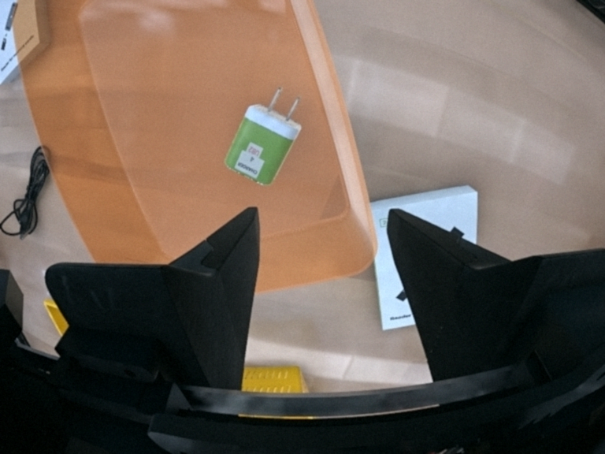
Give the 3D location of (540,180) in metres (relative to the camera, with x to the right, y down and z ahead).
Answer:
(0.196, -0.039, 0.188)

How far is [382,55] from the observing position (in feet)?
0.542

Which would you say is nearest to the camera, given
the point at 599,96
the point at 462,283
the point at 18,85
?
the point at 462,283

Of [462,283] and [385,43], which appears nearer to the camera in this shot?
[462,283]

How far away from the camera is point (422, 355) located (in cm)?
27.8

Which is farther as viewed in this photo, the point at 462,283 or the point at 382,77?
the point at 382,77

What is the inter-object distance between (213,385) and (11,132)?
35.8 centimetres

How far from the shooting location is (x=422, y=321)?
0.276 feet

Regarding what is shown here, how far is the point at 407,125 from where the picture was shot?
18.4 centimetres

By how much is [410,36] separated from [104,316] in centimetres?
20.9

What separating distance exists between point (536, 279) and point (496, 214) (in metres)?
0.203

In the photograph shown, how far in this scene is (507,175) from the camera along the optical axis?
0.190 metres

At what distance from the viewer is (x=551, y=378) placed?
1.40 inches

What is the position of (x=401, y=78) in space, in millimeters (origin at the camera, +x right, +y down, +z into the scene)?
(65, -97, 171)

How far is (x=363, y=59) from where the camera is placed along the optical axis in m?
0.168

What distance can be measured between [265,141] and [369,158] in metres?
0.075

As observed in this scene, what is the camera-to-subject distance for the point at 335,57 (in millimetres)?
169
